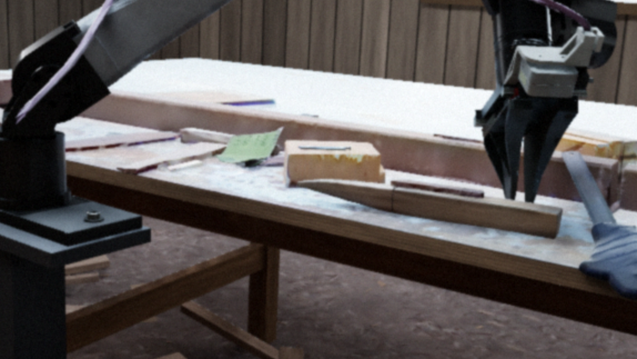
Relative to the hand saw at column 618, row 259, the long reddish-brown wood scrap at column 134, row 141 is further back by 43.1 cm.
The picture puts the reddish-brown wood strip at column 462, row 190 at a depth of 79.7 cm.
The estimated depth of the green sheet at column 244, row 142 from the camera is 107.2 cm.
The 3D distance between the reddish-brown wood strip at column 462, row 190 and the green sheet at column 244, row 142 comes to 36.6 cm.
